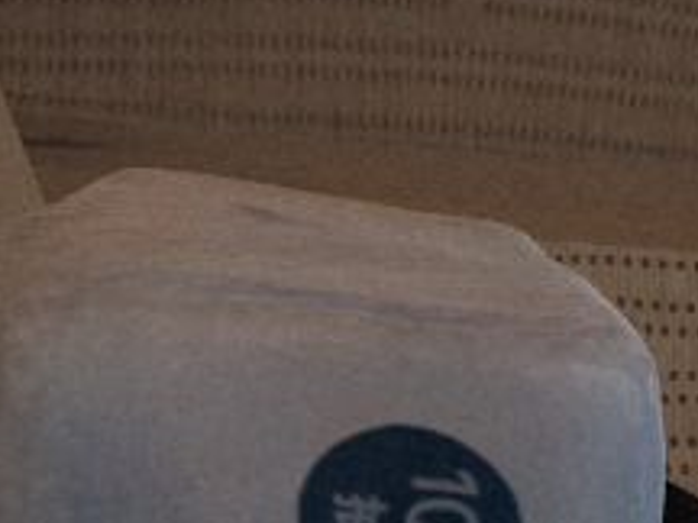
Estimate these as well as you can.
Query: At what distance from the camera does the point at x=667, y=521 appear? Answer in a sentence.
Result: The distance from the camera to the point at x=667, y=521 is 40.1 centimetres.
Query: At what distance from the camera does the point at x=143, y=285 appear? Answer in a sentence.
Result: The distance from the camera to the point at x=143, y=285 is 11.1 centimetres.
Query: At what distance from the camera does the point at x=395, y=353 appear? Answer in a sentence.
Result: The distance from the camera to the point at x=395, y=353 is 11.3 centimetres.
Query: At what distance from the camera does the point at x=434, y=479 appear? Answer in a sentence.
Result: The distance from the camera to the point at x=434, y=479 is 11.5 centimetres.
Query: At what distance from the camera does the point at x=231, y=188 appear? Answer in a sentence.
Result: The distance from the camera to the point at x=231, y=188 is 18.6 centimetres.
